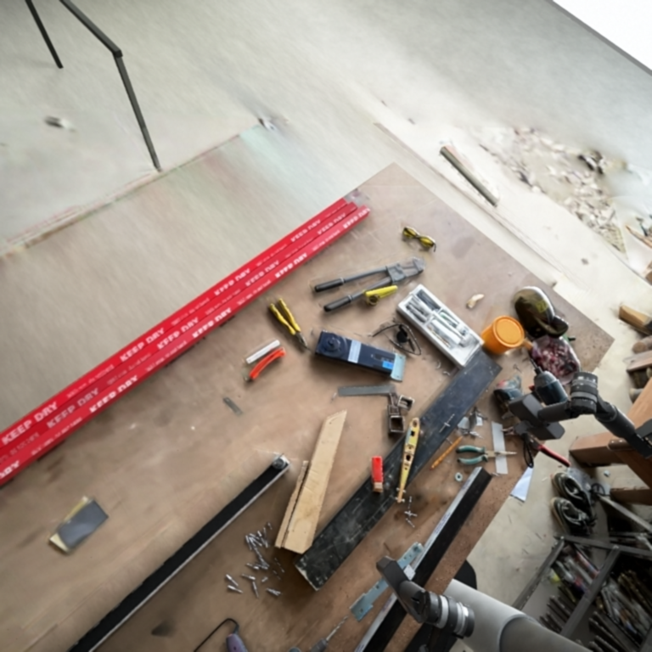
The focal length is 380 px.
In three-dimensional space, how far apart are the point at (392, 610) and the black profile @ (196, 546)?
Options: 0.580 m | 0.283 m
0.580 m
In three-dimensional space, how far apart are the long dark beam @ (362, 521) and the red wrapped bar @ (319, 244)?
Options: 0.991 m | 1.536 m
0.991 m
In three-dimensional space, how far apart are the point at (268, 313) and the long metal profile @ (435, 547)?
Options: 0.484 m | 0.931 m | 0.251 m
0.931 m
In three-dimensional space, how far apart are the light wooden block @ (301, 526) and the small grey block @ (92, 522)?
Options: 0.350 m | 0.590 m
0.590 m
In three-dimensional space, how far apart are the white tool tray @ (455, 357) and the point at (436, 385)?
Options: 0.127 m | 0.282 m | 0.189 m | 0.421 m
0.127 m
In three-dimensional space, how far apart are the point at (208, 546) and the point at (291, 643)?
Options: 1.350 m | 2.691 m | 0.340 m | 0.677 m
0.340 m
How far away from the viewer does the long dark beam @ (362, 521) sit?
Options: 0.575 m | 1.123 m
1.123 m
